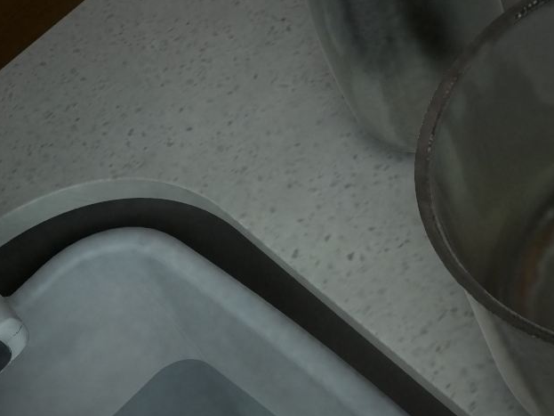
1. Which of these two is further from the camera: the surface at x=207, y=1, the surface at x=543, y=371?
The surface at x=207, y=1.
2. Which of these two is further from the camera: the surface at x=464, y=60, the surface at x=105, y=223?
The surface at x=105, y=223.
3. Which of these two is further from the camera: the surface at x=377, y=162, the surface at x=36, y=43?
The surface at x=36, y=43.
4. how far apart the surface at x=36, y=43 and the surface at x=377, y=162
~253 mm.
5. Find the depth of the surface at x=297, y=393.
~596 mm.
6. Length of the straight line joining the surface at x=207, y=1 and the surface at x=297, y=393?
~232 mm.
7. how far is it the surface at x=543, y=371 to the surface at x=464, y=60
~118 mm.
